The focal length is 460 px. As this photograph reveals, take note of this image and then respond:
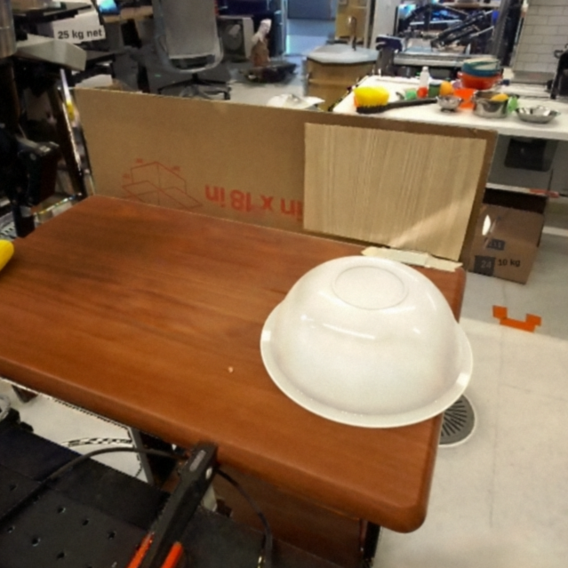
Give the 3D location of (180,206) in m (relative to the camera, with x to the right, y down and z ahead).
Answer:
(-0.164, -0.123, 0.729)

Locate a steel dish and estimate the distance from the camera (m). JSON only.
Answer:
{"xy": [534, 113], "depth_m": 1.504}

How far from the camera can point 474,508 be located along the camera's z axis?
43.97 inches

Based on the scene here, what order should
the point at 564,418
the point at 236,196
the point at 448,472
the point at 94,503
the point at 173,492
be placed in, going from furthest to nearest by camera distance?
1. the point at 564,418
2. the point at 448,472
3. the point at 236,196
4. the point at 94,503
5. the point at 173,492

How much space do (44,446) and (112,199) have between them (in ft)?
1.418

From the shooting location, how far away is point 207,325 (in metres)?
0.498

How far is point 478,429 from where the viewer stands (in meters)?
1.291

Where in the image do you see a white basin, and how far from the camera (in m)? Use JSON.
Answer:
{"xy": [346, 323], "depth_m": 0.397}

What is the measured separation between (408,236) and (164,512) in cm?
42.4

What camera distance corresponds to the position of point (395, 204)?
0.587 metres

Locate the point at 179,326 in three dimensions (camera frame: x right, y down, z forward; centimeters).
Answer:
(-11.2, 4.5, 49.8)

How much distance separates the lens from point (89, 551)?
0.349m

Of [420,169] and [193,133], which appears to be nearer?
[420,169]

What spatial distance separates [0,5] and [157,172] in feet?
1.143

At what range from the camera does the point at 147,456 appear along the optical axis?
1020mm

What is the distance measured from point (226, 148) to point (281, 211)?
117 mm

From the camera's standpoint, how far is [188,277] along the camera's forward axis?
57.0cm

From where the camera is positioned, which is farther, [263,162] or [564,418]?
[564,418]

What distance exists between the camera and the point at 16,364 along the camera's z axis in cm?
45.9
